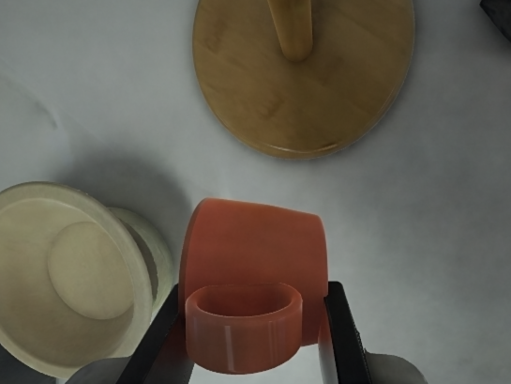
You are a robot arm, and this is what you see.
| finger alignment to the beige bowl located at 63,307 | left: 0.195 meters / down: 0.108 meters |
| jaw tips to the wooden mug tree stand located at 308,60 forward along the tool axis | 0.161 meters |
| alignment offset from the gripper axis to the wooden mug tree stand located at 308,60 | right: 0.025 meters / up: 0.091 meters |
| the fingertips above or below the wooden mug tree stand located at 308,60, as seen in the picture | below |
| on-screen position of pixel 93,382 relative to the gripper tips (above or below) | below |
